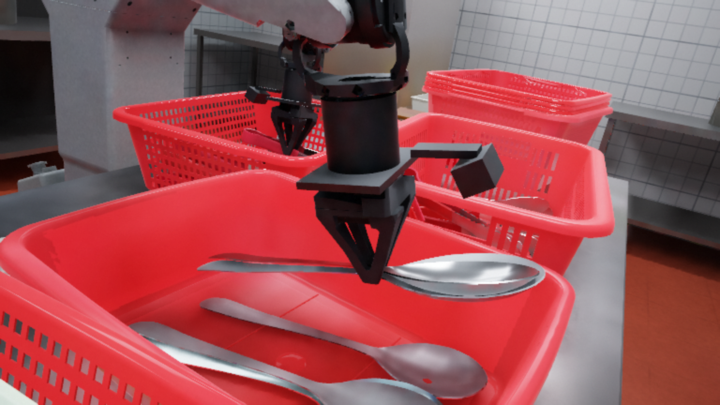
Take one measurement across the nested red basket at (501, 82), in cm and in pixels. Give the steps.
Actual span ≈ 35.1 cm
Edges: (444, 70), (597, 101)
Apparent span = √((597 - 444)² + (101 - 70)²) = 156 px
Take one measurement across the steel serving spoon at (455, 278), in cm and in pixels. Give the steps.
Actual span ≈ 10.0 cm
Edges: (397, 278), (533, 278)
Apparent span = 533 - 397 = 136 px
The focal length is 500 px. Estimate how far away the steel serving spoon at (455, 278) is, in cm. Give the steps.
Distance from the camera = focal length · actual span / apparent span = 500 · 10.0 / 136 = 36.8 cm
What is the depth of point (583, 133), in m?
1.178
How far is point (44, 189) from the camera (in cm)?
73.9
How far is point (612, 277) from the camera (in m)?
0.744
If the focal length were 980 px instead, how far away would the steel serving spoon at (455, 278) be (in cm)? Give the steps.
Distance from the camera = focal length · actual span / apparent span = 980 · 10.0 / 136 = 72.1 cm
